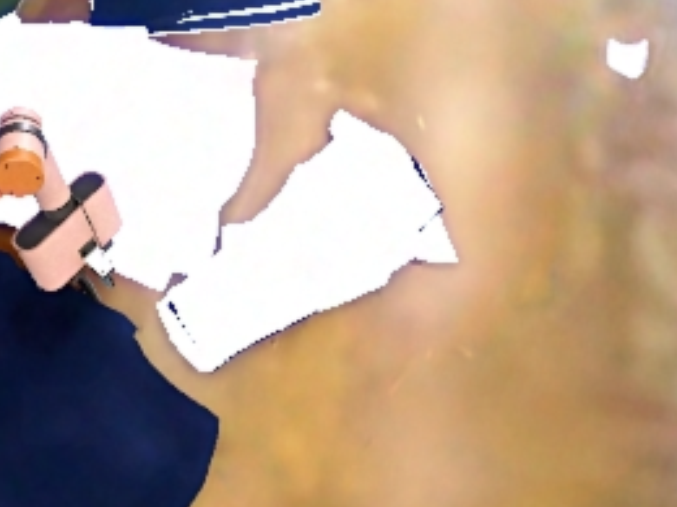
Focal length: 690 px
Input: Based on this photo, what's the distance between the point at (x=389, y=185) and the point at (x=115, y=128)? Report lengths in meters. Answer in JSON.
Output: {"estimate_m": 0.44}
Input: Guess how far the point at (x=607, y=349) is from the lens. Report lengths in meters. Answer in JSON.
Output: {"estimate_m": 1.07}
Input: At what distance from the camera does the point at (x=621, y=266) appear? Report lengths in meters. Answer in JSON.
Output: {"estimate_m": 1.12}
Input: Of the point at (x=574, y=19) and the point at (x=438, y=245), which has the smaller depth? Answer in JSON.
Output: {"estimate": "point at (x=438, y=245)"}
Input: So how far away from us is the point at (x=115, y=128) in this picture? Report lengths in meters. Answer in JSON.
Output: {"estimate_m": 1.03}
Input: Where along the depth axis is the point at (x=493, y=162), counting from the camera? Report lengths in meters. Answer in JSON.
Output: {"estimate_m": 1.14}
